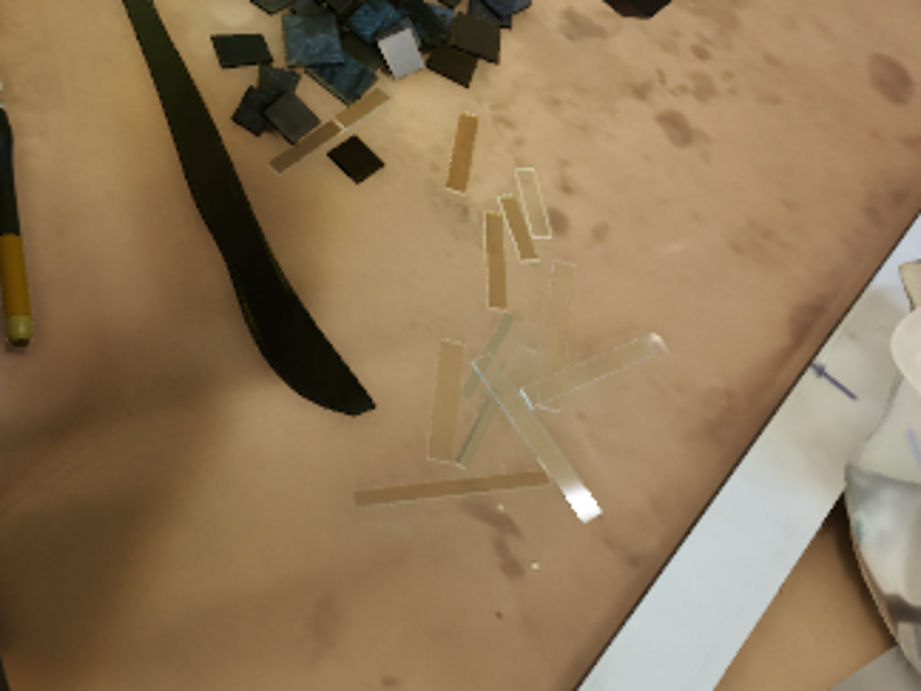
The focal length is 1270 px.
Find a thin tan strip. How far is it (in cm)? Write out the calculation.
Location: (362, 499)
Opposite edges: (352, 500), (546, 477)
Apparent size = √((546 − 352)² + (500 − 477)²) = 195 px
Real size ≈ 10.0 cm
Distance from the camera = focal length × real size ÷ apparent size = 1270 × 10.0 ÷ 195 = 65.1 cm
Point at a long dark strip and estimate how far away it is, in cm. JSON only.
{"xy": [331, 385], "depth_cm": 63.0}
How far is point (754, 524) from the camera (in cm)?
62.2
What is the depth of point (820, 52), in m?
0.83
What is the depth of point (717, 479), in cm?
65.9
